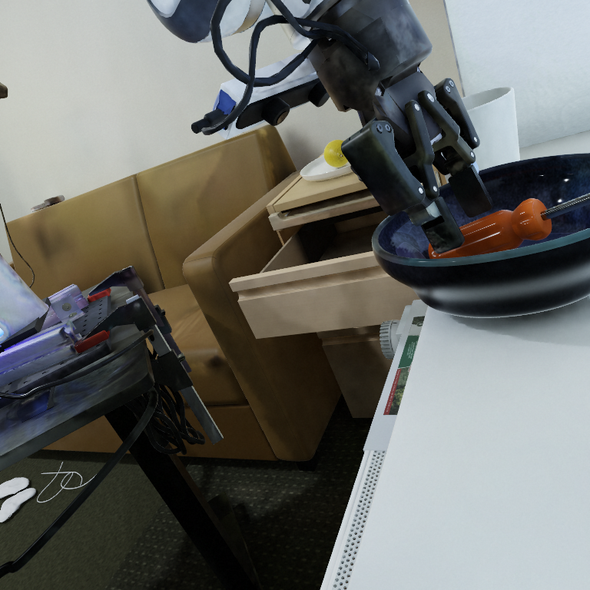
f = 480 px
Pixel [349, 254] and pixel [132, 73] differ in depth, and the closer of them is pixel [349, 254].
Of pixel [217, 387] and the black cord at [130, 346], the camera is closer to the black cord at [130, 346].
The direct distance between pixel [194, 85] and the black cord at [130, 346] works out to 1.51 m.
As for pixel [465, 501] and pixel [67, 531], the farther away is pixel [67, 531].
